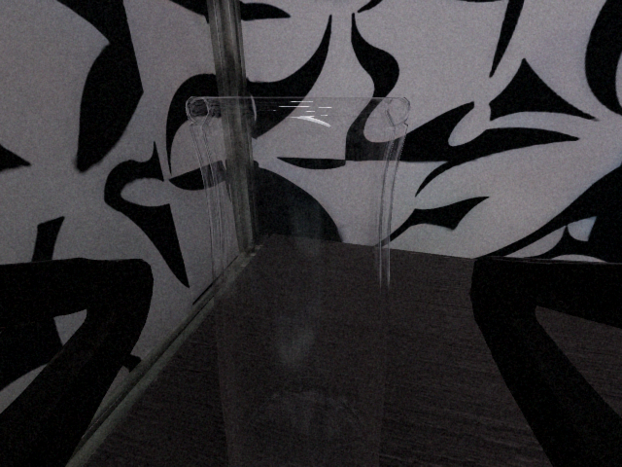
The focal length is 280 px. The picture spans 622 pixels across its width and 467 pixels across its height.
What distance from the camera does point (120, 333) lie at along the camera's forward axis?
0.225 feet

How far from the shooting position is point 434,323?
0.894 ft

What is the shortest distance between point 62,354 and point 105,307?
12 millimetres

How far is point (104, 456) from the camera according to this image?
171 mm

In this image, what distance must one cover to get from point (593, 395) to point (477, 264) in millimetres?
34

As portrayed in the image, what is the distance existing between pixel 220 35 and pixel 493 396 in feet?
1.529

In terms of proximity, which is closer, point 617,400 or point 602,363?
point 617,400

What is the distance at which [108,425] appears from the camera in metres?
0.198

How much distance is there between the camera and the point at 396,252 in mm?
399

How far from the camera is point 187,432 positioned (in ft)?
0.601

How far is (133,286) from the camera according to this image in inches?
2.87

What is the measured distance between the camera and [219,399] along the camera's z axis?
0.203 m

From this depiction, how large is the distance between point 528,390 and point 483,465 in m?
0.161

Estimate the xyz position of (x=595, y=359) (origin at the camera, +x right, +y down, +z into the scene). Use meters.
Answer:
(0.240, 0.106, 0.236)

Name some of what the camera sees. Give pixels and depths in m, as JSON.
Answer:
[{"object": "clear vase", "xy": [297, 163], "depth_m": 0.064}]

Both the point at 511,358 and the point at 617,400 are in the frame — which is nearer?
the point at 511,358

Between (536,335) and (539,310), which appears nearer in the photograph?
(536,335)

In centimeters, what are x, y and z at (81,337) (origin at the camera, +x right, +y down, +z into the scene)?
(-5.3, 2.4, 6.4)
